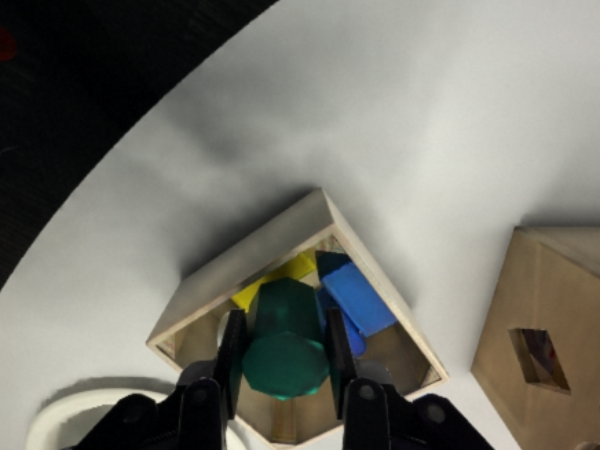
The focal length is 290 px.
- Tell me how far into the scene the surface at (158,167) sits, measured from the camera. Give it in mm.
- Roughly 186 mm.
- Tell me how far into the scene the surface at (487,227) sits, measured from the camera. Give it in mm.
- Roughly 213 mm.
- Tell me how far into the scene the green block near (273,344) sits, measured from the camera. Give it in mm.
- Roughly 122 mm.
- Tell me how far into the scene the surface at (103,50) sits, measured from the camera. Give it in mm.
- Roughly 765 mm.
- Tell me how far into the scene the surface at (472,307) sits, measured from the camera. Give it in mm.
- Roughly 242 mm.
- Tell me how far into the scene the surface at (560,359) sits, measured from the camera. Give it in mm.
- Roughly 181 mm.
